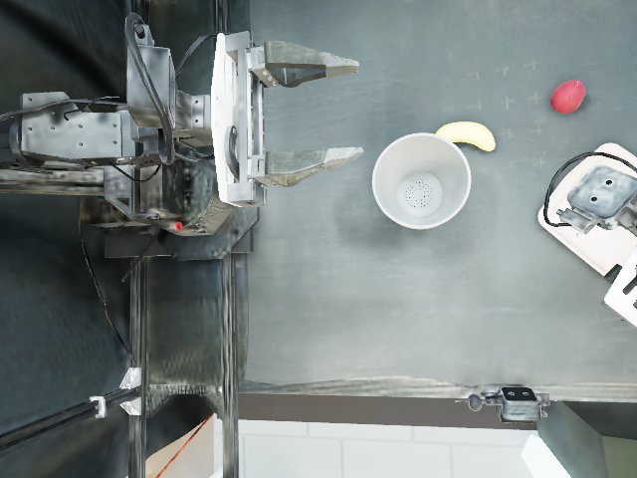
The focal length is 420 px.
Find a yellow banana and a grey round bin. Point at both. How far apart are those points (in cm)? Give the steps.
Yellow banana: pixel (470, 135), depth: about 60.8 cm
Grey round bin: pixel (441, 178), depth: about 62.9 cm
Gap across the image: about 6.9 cm
Depth gap = 62.9 - 60.8 = 2.1 cm
Straight-line distance = sqrt(gap across the image^2 + depth gap^2) = sqrt(6.9^2 + 2.1^2) = 7.2 cm
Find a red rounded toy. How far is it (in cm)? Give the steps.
Location: (560, 99)
Edges: (555, 109), (582, 83)
Apparent size = sqrt((582 - 555)^2 + (109 - 83)^2) = 37 px
Real size: about 5.1 cm
Distance = focal length * real size / apparent size = 420 * 5.1 / 37 = 57.9 cm
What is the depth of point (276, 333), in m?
0.679
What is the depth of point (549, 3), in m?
0.626
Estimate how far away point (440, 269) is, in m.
0.631
